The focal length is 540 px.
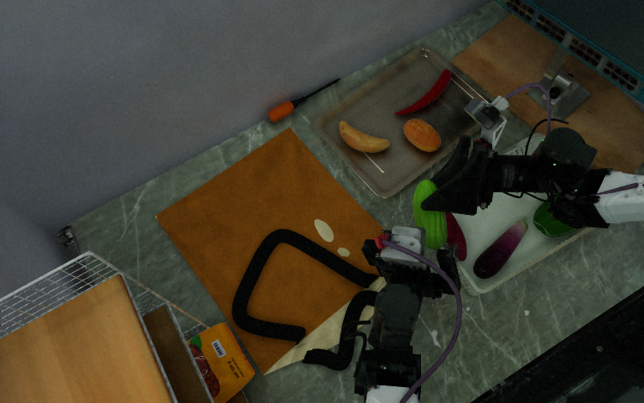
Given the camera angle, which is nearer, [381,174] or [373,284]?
[373,284]

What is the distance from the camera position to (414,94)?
3.929 ft

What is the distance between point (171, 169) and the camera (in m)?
1.152

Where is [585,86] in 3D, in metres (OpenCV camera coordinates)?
(0.580, -0.252, 1.177)

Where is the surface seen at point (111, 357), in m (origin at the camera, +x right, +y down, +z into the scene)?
(-0.230, 0.170, 0.584)

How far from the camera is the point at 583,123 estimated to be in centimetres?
113.9

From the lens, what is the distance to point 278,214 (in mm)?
1088

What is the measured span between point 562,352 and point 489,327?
130 millimetres

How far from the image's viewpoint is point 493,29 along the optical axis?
1.254 m

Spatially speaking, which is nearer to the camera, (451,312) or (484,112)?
(484,112)

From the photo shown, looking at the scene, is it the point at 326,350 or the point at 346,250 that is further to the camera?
the point at 346,250

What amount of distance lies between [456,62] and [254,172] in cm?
52.4

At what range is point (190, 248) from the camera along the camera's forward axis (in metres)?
1.068

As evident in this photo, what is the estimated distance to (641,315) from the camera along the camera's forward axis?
958 millimetres

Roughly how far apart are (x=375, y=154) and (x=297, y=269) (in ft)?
0.980

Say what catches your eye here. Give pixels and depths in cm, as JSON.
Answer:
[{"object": "red chili pepper", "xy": [438, 86], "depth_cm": 117.1}, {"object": "curved croissant", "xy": [347, 130], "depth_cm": 113.0}, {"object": "round bread", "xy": [429, 135], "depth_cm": 111.0}, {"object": "flat orange-brown rectangle", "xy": [286, 306], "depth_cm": 101.1}, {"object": "wire shelf rack", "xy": [120, 358], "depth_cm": 58.3}, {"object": "purple eggplant", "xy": [495, 250], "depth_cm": 100.1}]

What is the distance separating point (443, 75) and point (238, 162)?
0.489 m

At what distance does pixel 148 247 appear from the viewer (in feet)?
3.545
